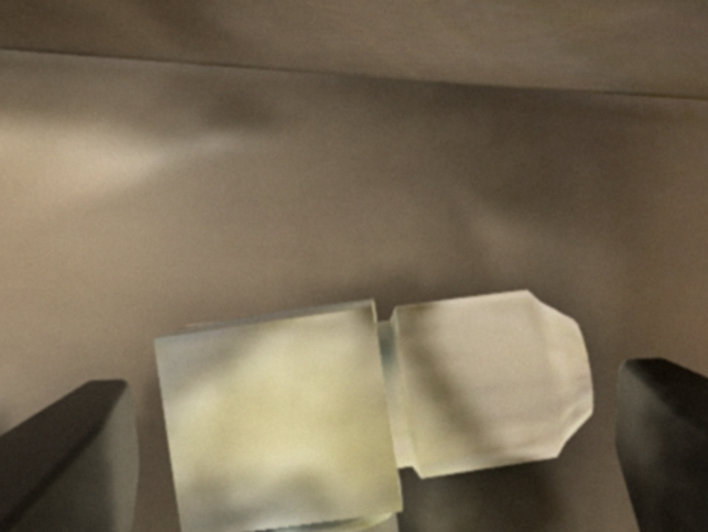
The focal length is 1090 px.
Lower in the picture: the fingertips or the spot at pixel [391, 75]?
The fingertips are lower in the picture.

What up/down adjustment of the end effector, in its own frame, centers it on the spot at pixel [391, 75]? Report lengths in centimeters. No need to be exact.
Shift 3cm up.

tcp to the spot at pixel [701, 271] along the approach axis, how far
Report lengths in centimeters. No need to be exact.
1cm in the pointing direction.

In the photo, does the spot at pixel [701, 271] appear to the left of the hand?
No.

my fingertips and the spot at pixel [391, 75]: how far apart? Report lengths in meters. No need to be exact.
Close to 0.04m.

